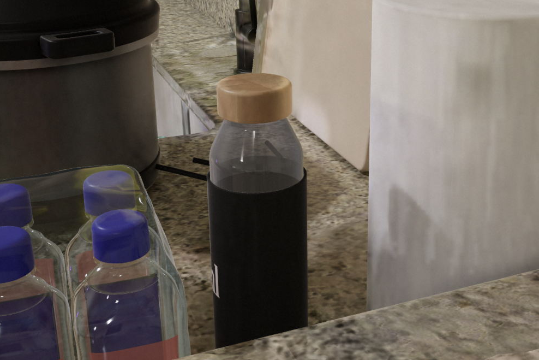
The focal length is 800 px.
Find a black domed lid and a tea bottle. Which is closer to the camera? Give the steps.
Black domed lid: pixel (78, 7), depth ≈ 78.1 cm
Tea bottle: pixel (253, 278), depth ≈ 54.6 cm
Compare the depths: 54.6 < 78.1
Closer: tea bottle
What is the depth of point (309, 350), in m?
0.443
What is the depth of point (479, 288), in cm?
50.6
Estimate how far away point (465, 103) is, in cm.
51.2
